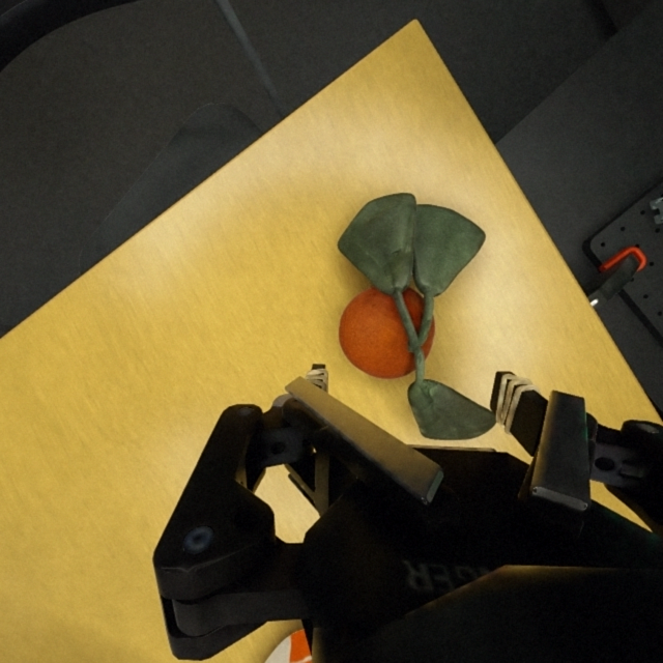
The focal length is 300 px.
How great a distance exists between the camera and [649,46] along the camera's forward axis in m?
0.324

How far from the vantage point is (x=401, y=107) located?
0.859ft

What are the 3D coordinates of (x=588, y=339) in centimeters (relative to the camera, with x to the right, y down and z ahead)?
(23.5, 0.7, 27.6)

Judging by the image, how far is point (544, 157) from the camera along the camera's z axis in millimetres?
342

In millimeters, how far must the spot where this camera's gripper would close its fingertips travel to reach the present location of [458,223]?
145

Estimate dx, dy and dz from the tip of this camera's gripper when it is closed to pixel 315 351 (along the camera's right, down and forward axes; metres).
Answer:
(-0.054, -0.005, 0.121)

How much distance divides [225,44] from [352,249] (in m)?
1.456

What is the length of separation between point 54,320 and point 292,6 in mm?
1486

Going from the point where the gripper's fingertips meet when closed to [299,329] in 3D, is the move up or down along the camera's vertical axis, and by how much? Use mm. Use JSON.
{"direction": "up", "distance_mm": 25}

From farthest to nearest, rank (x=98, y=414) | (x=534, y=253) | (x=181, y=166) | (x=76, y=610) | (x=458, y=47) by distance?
(x=458, y=47) → (x=181, y=166) → (x=76, y=610) → (x=98, y=414) → (x=534, y=253)

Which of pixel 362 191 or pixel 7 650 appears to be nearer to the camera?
pixel 362 191

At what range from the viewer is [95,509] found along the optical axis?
318mm

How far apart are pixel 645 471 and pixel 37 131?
6.298ft

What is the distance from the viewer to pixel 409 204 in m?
0.222

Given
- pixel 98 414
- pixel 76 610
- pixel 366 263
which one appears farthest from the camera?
pixel 76 610

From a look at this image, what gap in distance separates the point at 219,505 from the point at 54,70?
6.196ft

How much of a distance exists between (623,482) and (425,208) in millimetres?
207

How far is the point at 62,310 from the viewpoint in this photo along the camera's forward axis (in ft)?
0.970

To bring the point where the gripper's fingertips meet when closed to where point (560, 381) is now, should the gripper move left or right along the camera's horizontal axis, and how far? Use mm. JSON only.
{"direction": "right", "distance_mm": 174}

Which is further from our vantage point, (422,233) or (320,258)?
(320,258)

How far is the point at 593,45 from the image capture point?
1125 millimetres

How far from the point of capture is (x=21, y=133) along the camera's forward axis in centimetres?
123.0

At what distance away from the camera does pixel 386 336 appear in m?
0.214

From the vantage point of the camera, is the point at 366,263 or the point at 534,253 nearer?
the point at 366,263

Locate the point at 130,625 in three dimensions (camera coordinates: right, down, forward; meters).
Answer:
(-0.221, 0.322, 0.332)

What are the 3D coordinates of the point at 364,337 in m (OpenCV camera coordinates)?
(0.023, 0.004, 0.217)
